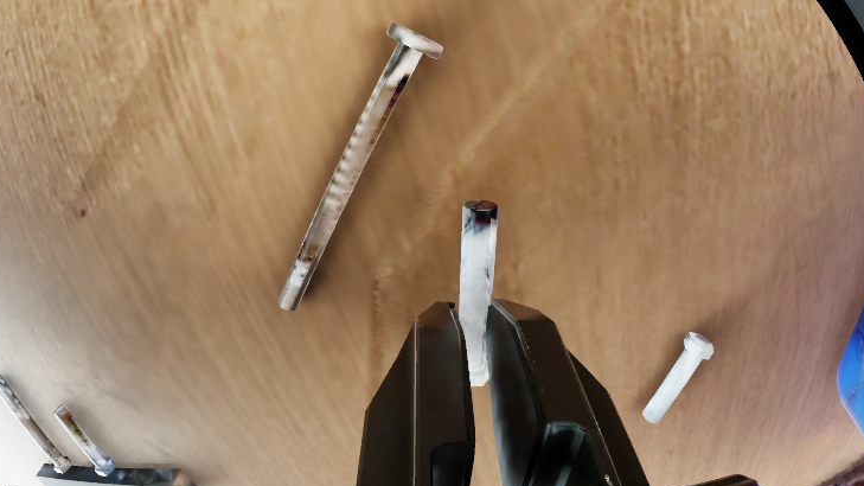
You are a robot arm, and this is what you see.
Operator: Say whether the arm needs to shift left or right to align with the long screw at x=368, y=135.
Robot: Left
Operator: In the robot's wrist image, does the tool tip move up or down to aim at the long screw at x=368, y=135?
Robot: Up
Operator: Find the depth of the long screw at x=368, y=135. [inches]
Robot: Around 4.0 inches
